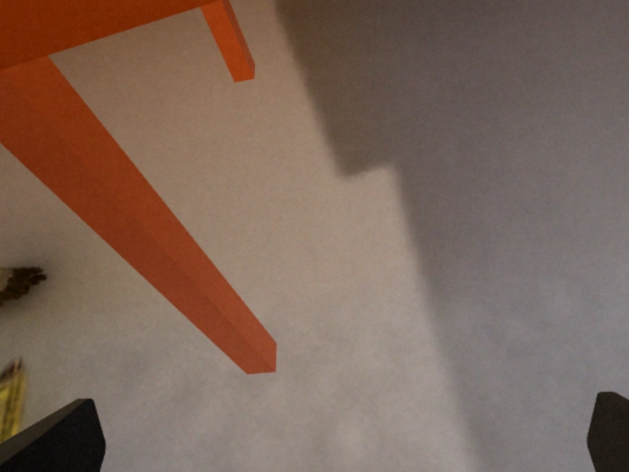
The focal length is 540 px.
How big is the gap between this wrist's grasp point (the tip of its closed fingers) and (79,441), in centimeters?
5.1

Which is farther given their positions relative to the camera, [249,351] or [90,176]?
[249,351]

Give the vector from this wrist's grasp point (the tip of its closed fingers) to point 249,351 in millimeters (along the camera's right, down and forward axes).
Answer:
(-94, 119, 622)

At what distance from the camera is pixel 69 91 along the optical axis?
395 mm

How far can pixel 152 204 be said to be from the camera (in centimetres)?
49.7

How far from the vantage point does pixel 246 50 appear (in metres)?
1.141

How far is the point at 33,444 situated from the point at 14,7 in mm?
178

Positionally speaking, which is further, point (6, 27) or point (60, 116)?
point (60, 116)

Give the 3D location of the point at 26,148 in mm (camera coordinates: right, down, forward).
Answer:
(-205, -63, 390)

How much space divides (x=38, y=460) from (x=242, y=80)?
1.159 meters

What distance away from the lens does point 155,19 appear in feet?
0.712

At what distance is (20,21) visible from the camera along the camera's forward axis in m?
0.208

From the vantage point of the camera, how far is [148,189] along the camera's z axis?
492 millimetres

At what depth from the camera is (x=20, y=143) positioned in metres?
0.386

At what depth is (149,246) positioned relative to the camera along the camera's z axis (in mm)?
502

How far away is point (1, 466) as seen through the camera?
3.19 inches

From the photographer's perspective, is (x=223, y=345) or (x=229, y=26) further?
(x=229, y=26)

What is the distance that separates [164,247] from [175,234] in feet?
0.093

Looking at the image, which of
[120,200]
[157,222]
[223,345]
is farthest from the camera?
[223,345]

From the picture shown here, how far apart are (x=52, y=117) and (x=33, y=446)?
335 mm

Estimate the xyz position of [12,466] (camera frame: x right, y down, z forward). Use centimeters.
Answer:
(-4.6, 3.5, 8.3)

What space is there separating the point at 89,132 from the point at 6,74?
0.270 feet

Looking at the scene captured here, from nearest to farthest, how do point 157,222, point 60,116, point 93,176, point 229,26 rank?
1. point 60,116
2. point 93,176
3. point 157,222
4. point 229,26

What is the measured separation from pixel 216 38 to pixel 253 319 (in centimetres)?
63.3

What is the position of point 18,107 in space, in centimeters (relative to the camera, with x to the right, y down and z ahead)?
(-19.3, -8.4, 35.7)

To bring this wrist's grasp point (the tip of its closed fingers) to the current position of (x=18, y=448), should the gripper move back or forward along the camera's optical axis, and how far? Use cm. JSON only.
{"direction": "back", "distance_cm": 2.3}

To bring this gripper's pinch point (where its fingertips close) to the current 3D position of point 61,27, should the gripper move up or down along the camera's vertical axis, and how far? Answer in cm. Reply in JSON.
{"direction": "up", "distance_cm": 11.9}
